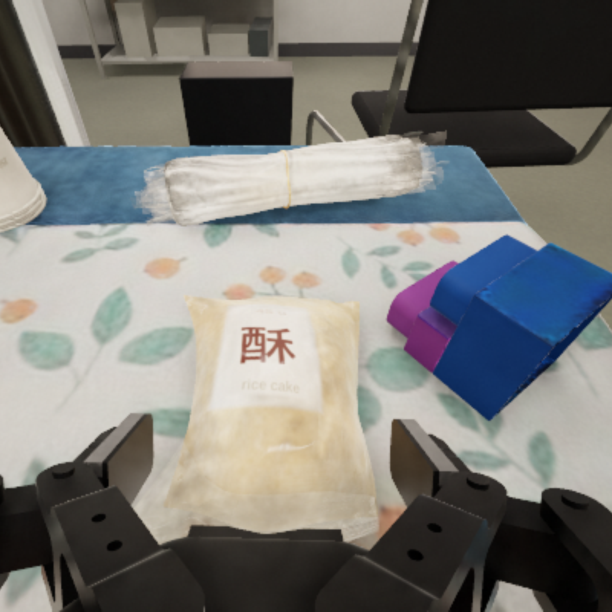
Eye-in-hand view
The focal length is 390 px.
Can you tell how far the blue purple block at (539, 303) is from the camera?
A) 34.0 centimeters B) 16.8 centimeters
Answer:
B) 16.8 centimeters
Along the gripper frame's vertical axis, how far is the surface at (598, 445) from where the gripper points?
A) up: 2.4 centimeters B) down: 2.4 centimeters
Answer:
B) down: 2.4 centimeters
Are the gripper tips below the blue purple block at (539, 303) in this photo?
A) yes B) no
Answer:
A) yes
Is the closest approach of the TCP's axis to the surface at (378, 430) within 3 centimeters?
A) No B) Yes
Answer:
A) No
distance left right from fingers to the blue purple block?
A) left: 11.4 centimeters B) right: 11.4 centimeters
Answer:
B) right: 11.4 centimeters
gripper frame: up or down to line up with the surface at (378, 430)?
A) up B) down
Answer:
B) down
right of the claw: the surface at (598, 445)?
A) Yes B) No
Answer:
A) Yes
